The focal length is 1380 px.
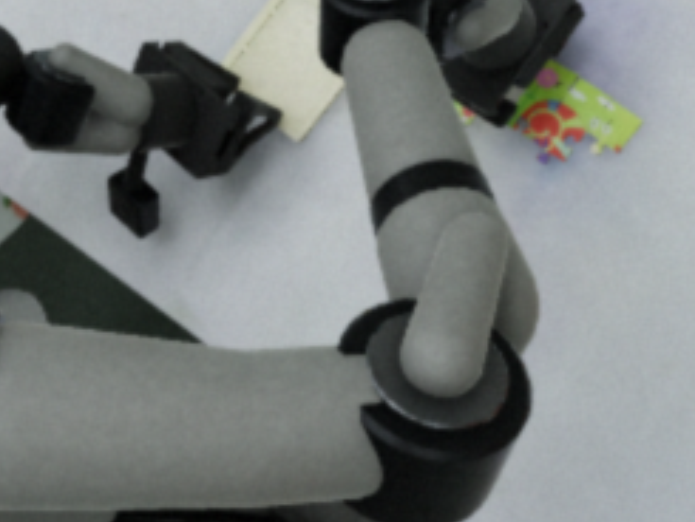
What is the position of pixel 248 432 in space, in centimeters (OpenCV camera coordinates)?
(-4.1, 7.0, 56.7)

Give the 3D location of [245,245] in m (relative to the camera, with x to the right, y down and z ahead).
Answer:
(-0.082, -0.013, 1.107)

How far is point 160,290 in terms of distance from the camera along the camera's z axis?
1.128m

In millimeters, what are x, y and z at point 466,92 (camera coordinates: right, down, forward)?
(81, -116, 944)

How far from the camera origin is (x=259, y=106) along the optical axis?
104.3 centimetres

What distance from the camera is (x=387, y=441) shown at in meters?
0.577

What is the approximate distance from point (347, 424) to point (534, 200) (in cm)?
47.9

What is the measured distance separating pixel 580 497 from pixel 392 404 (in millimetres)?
424

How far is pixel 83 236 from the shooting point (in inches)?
45.97

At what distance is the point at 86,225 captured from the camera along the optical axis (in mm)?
1169

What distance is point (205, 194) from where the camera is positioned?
44.51 inches

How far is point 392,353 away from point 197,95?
473 mm

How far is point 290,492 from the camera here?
0.583 metres

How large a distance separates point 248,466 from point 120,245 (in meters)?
0.610

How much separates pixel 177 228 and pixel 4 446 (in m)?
0.601

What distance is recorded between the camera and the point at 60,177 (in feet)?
3.902

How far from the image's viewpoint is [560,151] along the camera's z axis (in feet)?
3.348
